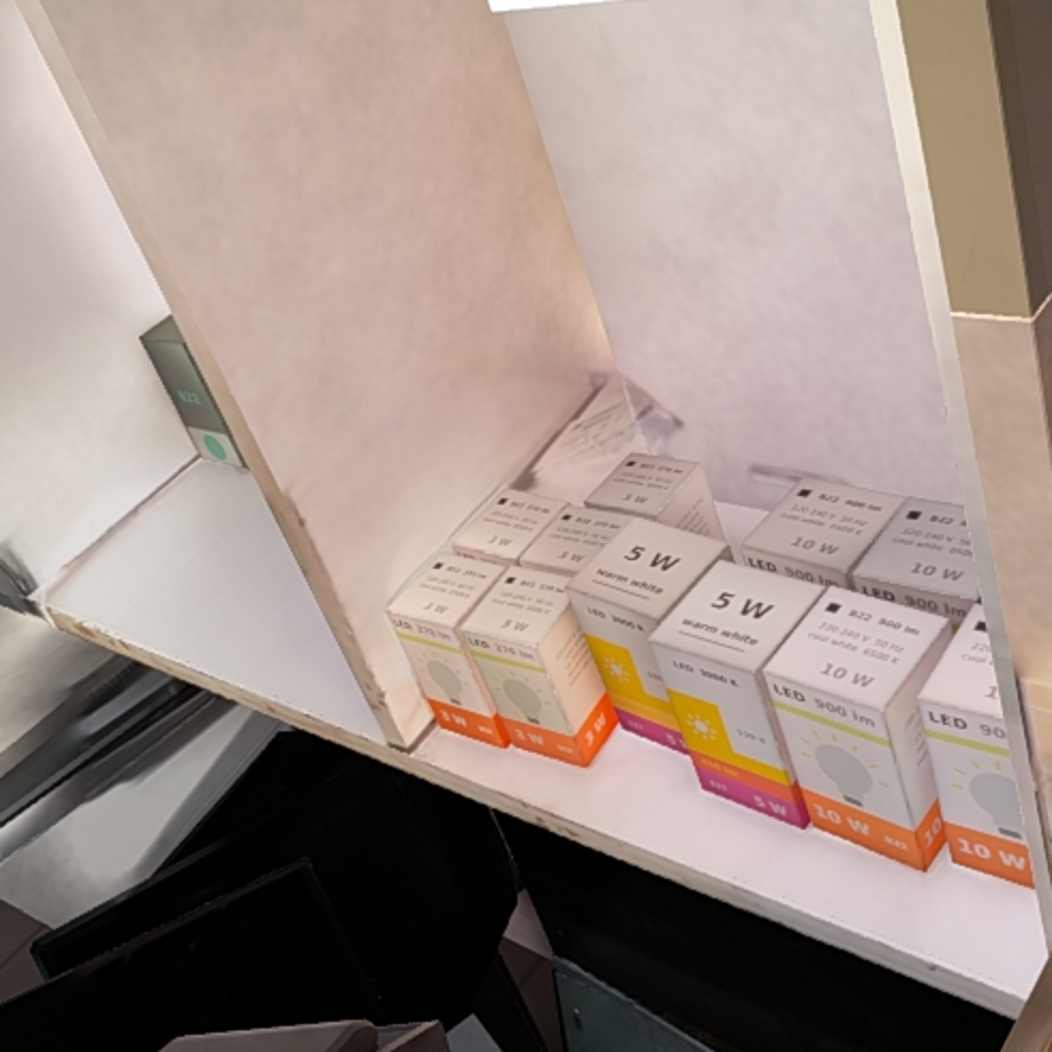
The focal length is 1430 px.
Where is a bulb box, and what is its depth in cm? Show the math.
Pixel: (751, 743)
Edges: (724, 797), (741, 564)
Size in the image = sqrt((741 - 724)^2 + (797 - 564)^2) = 234 px
Real size ≈ 12.3 cm
Depth = focal length * real size / size in the image = 1430 * 12.3 / 234 = 75.2 cm
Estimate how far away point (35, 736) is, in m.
1.244
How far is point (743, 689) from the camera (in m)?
0.662
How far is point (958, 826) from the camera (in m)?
0.641
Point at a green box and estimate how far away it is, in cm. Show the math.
Pixel: (182, 394)
Edges: (155, 325), (224, 463)
Size in the image = sqrt((224 - 155)^2 + (463 - 325)^2) = 154 px
Real size ≈ 13.1 cm
Depth = focal length * real size / size in the image = 1430 * 13.1 / 154 = 121.6 cm
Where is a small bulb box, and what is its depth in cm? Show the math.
Pixel: (454, 582)
Edges: (444, 554), (449, 731)
Size in the image = sqrt((449 - 444)^2 + (731 - 554)^2) = 177 px
Real size ≈ 10.7 cm
Depth = focal length * real size / size in the image = 1430 * 10.7 / 177 = 86.4 cm
